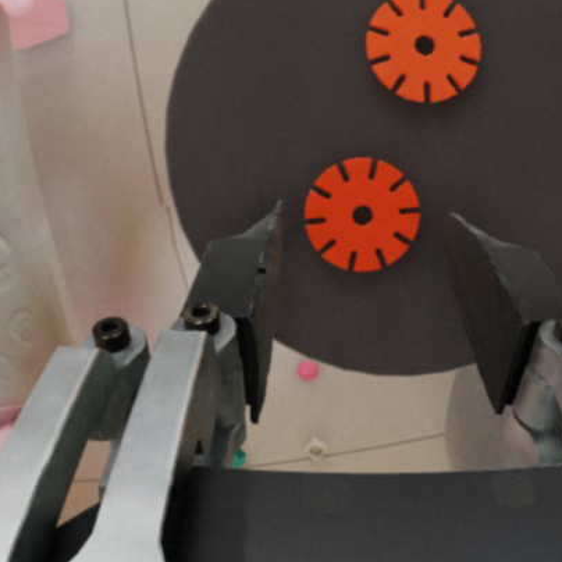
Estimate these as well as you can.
**Question:** When you look at this photo, can you tell me which of the two, the spot at pixel column 132, row 348 or the stool near column 237, row 132, is positioned farther away from the camera that took it?
**Answer:** The stool near column 237, row 132

**Question:** How far would I have to move to get from the stool near column 237, row 132 to the orange notched disc near column 402, row 49 in a straight line?
**Answer:** 5.2 centimetres

**Question:** What distance separates the orange notched disc near column 402, row 49 from the camera?
**Answer:** 12.7 centimetres

**Question:** Please report the distance between the lens and the spot at pixel column 363, row 170.
**Answer:** 13.8 centimetres

**Question:** How far does the camera sit from the spot at pixel column 330, row 0?
**Answer:** 12.6 centimetres

